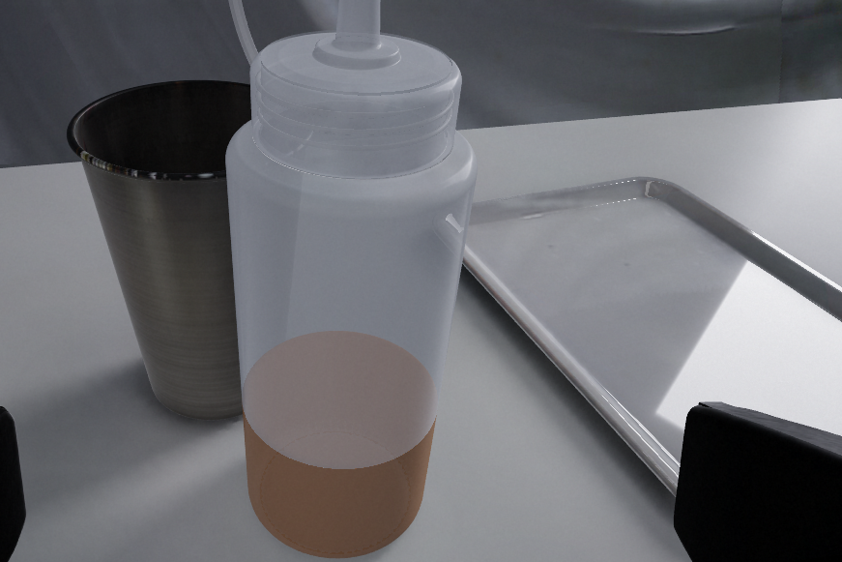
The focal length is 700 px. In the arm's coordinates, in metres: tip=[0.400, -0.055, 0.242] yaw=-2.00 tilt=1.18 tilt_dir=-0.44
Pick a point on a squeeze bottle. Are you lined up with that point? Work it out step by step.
Squeeze bottle: at (308, 309)
Going straight down, the gripper lands: below the picture
Gap right in the picture ≈ -0.009 m
Gap up in the picture ≈ 0.076 m
Picture right, in the arm's axes = (cos(yaw), sin(yaw)) = (cos(-2.00), sin(-2.00)) = (-0.416, -0.909)
Picture up, in the arm's axes = (-sin(yaw), cos(yaw)) = (0.909, -0.416)
Move = gap right × picture right + gap up × picture up = -0.009 × (-0.416, -0.909) + 0.076 × (0.909, -0.416) = (0.073, -0.023) m
New position = tip + move = (0.400, -0.055) + (0.073, -0.023) = (0.473, -0.078) m
Length of the move = √(0.073² + (-0.023)²) = 0.077 m
Lined up (within 0.02 m)? 0.077 ≥ 0.02, so no
